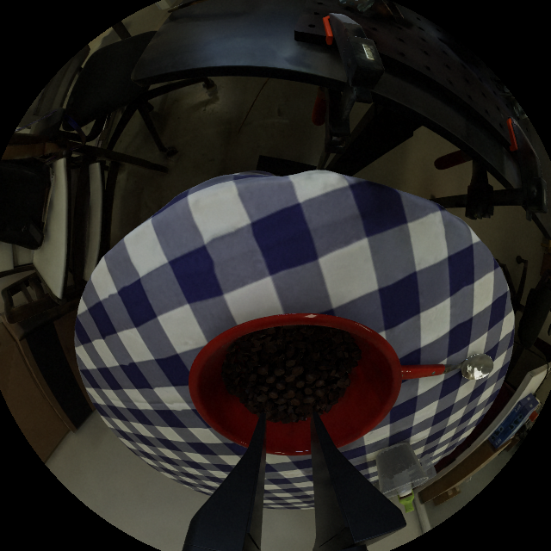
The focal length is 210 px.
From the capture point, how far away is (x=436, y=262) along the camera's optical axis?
0.483 feet

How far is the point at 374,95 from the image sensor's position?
0.331ft

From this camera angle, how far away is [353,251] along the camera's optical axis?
0.496 ft

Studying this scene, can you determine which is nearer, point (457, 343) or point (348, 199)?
point (348, 199)

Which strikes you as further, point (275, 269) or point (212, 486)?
point (212, 486)

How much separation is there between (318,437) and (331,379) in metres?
0.104

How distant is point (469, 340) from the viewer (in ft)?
0.543

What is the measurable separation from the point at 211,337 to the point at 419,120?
0.271m

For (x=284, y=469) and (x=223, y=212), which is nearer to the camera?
(x=223, y=212)

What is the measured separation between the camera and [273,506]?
358 mm

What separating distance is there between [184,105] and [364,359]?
1.231 m

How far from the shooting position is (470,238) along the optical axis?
137mm

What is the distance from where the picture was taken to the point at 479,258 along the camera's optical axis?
0.462 ft

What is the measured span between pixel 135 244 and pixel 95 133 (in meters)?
0.881

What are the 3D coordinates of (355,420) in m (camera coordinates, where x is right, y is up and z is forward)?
(0.075, -0.136, 0.149)

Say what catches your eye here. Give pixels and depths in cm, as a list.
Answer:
- spoon (485, 362): 15.7 cm
- translucent container (392, 462): 18.9 cm
- red bowl (367, 408): 14.5 cm
- chair (102, 195): 47.8 cm

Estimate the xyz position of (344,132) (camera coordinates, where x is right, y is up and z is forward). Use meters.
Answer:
(0.058, 0.120, 0.136)

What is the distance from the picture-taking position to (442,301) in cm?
15.6
